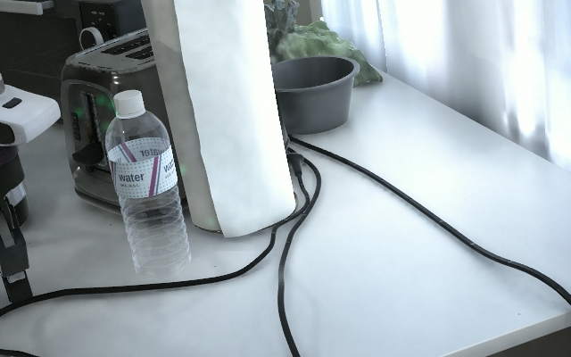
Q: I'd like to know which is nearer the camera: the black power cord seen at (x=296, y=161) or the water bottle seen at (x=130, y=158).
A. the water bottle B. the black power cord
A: A. the water bottle
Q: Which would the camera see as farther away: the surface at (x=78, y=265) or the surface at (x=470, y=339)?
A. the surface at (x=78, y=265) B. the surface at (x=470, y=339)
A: A. the surface at (x=78, y=265)
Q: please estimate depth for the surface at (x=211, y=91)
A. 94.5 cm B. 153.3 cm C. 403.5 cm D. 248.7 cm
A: A. 94.5 cm
